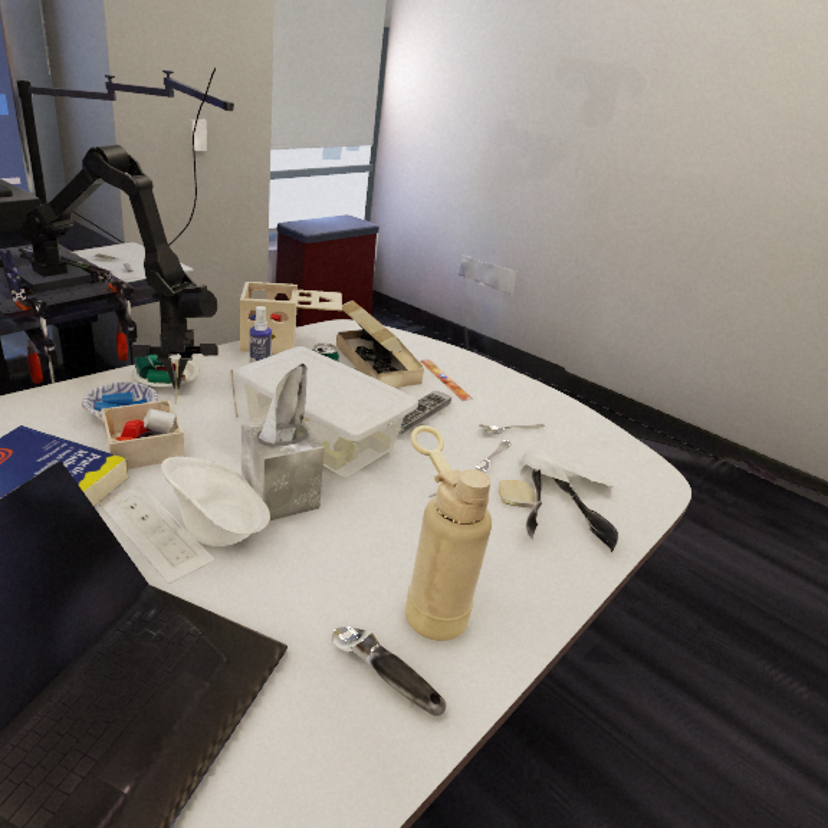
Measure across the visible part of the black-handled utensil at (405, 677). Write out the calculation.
True span ≈ 17.8 cm
Edges: (339, 627), (445, 707)
Apparent span = √((445 − 339)² + (707 − 627)²) = 133 px
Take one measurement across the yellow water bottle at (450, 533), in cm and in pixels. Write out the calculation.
True span ≈ 9.0 cm
Edges: (419, 532), (489, 535)
Apparent span = √((489 − 419)² + (535 − 532)²) = 70 px
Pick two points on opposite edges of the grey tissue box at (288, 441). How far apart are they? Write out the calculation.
True span ≈ 13.4 cm
Edges: (241, 452), (316, 436)
Apparent span = √((316 − 241)² + (452 − 436)²) = 77 px
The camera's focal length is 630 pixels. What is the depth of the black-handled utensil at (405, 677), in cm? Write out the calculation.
Distance from the camera = focal length × true span / apparent span = 630 × 17.8 / 133 = 84.3 cm
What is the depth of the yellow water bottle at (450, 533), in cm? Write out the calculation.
Distance from the camera = focal length × true span / apparent span = 630 × 9.0 / 70 = 81.0 cm
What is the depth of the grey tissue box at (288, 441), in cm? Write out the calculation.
Distance from the camera = focal length × true span / apparent span = 630 × 13.4 / 77 = 109.6 cm
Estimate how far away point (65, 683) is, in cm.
77.0
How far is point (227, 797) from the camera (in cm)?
68.4
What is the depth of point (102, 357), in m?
2.992
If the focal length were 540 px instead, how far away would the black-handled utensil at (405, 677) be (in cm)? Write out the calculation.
Distance from the camera = focal length × true span / apparent span = 540 × 17.8 / 133 = 72.3 cm
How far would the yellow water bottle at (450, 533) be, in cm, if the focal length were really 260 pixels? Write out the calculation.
Distance from the camera = focal length × true span / apparent span = 260 × 9.0 / 70 = 33.4 cm
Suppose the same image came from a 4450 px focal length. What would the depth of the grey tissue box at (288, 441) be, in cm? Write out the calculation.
Distance from the camera = focal length × true span / apparent span = 4450 × 13.4 / 77 = 774.4 cm
